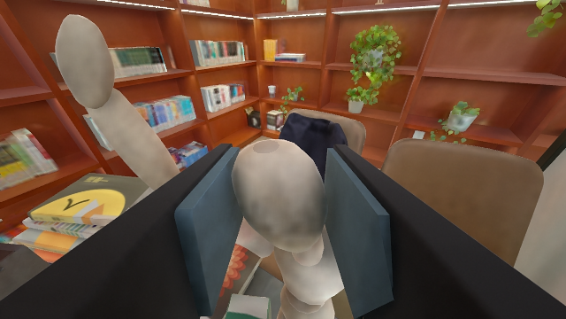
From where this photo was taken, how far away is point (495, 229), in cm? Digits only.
58.4
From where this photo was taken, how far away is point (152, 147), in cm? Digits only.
7.5
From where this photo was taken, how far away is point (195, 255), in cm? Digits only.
3.5
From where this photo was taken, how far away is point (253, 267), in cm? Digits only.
36.6
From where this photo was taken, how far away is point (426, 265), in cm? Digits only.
2.4
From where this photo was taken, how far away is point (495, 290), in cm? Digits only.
1.9
